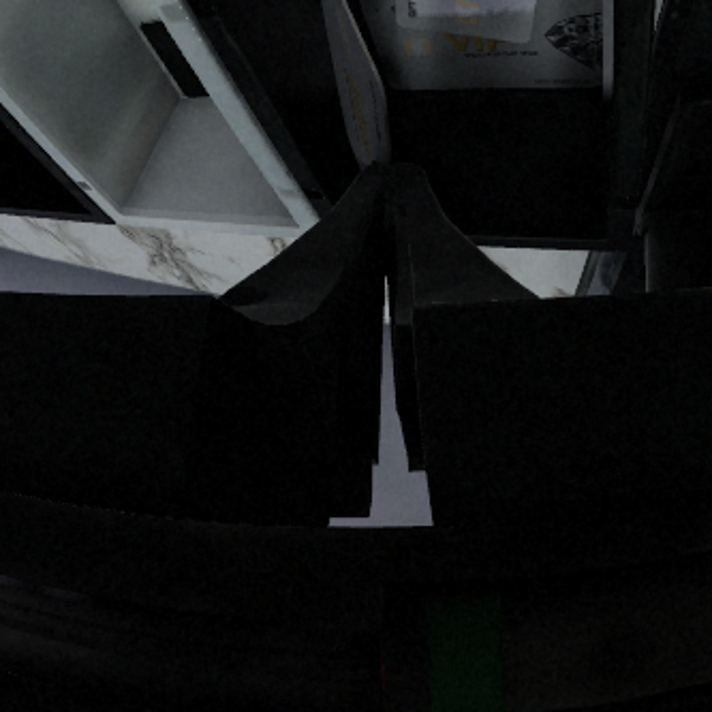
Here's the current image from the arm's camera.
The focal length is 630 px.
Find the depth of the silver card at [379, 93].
4.1 in.
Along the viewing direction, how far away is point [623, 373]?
1.3 in.
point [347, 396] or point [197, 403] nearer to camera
Point [197, 403].
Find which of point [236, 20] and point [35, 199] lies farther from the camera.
Point [35, 199].
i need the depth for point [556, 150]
9.0 in.
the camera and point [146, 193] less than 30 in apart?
Yep.
